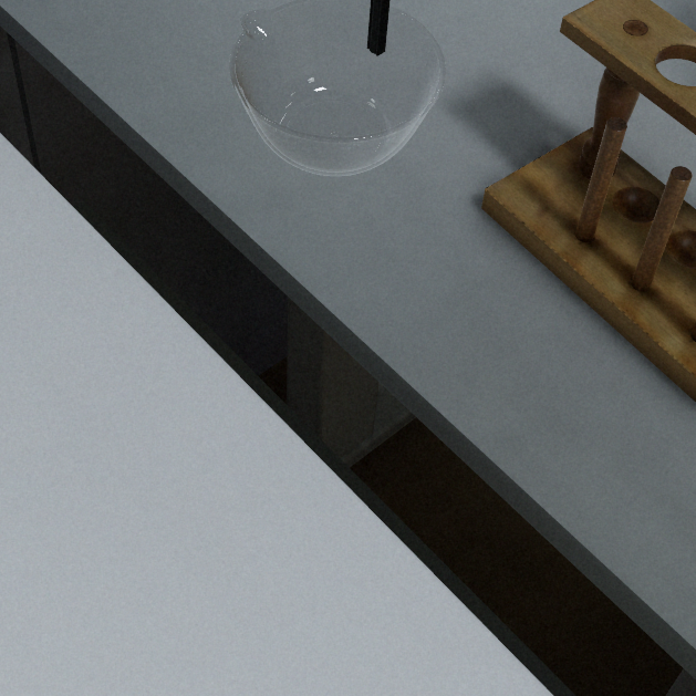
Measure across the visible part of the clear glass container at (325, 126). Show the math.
Real span ≈ 8.7 cm
Opposite edges: (244, 106), (443, 58)
Span in pixels = √((443 - 244)² + (106 - 58)²) = 205 px
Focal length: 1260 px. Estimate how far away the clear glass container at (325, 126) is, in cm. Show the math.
Distance = focal length · real span / span in pixels = 1260 · 8.7 / 205 = 53.5 cm
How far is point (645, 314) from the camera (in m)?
0.47
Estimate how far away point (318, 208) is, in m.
0.52
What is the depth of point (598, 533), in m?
0.43
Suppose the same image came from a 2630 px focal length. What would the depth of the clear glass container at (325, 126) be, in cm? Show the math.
Distance = focal length · real span / span in pixels = 2630 · 8.7 / 205 = 111.6 cm
